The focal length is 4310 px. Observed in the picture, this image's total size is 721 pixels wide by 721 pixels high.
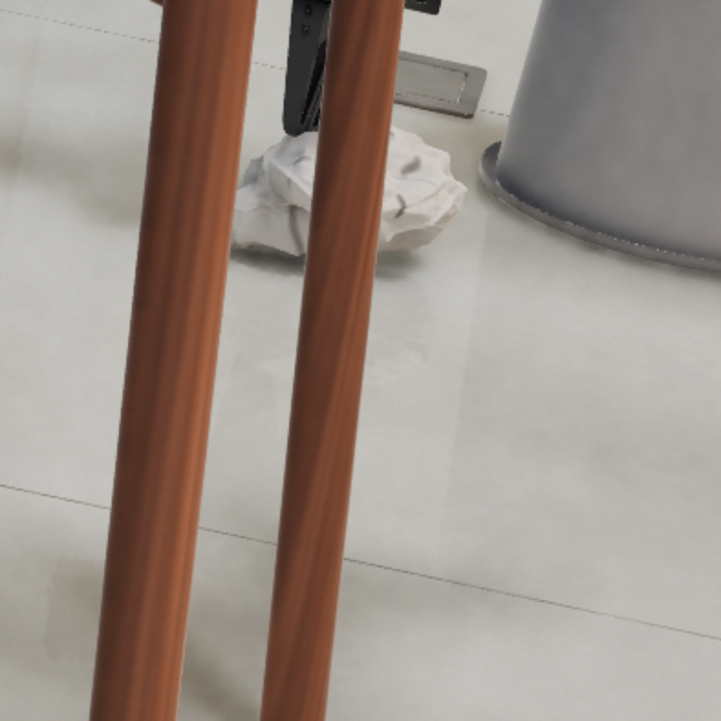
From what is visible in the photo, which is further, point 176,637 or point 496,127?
point 496,127

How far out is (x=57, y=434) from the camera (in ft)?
6.383

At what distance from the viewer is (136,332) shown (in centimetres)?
122.4

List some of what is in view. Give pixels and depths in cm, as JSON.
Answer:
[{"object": "grey square panel", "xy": [430, 105], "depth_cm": 260.2}]

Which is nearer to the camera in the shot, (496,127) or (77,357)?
(77,357)

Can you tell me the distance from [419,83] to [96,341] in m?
0.614

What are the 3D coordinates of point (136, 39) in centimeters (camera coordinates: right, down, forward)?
(-13.7, -19.6, 263.0)

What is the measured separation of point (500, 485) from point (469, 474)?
0.016m

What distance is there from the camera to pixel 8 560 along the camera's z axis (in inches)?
70.50

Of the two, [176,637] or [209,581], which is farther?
[209,581]

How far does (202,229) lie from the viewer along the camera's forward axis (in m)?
1.212

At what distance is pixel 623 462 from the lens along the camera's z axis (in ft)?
6.761

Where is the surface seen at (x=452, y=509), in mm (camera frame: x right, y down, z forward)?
(42, 68, 1953)

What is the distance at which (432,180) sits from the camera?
2255 mm

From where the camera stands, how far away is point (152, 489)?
4.035 ft

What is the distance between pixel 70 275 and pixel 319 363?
601 millimetres

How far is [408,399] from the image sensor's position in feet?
6.845
